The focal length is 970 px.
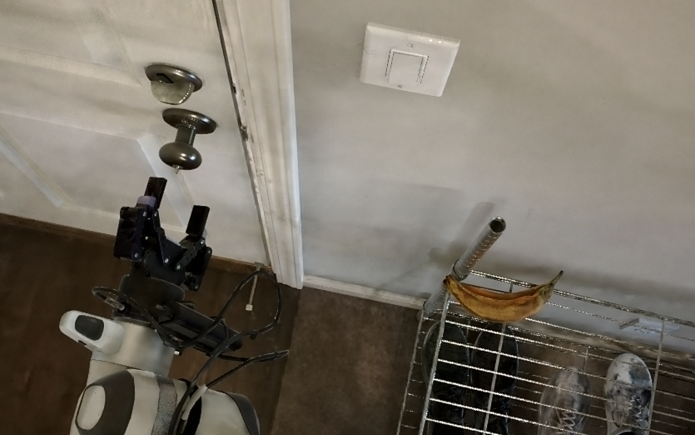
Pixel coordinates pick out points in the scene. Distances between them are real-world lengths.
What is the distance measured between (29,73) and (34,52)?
0.061m

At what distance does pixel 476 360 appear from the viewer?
1.868 metres

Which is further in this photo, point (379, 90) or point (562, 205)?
point (562, 205)

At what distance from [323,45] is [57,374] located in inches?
54.05

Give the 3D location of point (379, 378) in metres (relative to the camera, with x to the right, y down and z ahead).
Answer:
(0.066, 0.337, 2.045)

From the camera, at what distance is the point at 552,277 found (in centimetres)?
160.8

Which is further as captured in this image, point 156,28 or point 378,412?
point 378,412

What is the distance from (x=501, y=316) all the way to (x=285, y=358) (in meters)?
0.722

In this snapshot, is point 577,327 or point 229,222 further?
point 577,327

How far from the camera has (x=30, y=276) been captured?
6.820 feet

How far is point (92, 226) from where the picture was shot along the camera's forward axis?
1997mm

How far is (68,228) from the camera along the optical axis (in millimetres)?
2089

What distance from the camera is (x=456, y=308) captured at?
2020mm

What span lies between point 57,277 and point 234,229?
53.4cm

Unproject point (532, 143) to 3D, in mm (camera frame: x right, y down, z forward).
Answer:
(195, -78, 1028)

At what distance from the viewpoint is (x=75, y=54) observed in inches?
41.47

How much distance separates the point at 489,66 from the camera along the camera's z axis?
859 mm
